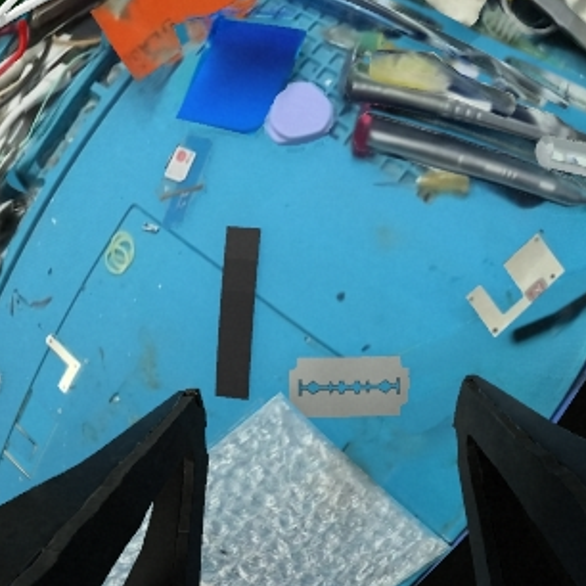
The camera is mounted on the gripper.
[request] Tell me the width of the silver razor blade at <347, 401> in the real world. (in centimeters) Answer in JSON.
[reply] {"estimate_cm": 2.2}
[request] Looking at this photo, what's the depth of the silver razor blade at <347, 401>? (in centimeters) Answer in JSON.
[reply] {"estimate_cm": 14.6}
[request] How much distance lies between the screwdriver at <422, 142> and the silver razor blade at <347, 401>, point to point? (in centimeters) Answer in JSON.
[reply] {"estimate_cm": 9.1}
